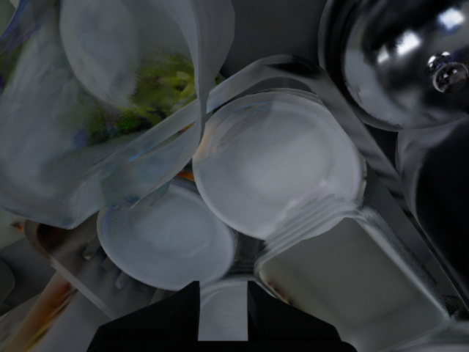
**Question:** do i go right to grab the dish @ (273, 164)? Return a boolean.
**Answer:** true

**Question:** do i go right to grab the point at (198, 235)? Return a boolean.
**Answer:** false

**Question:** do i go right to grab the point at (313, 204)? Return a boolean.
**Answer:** true

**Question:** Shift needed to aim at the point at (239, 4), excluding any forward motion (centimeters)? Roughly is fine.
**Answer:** right by 1, up by 12

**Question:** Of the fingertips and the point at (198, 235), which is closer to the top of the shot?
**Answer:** the point at (198, 235)

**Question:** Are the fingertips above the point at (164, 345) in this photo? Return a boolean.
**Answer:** true

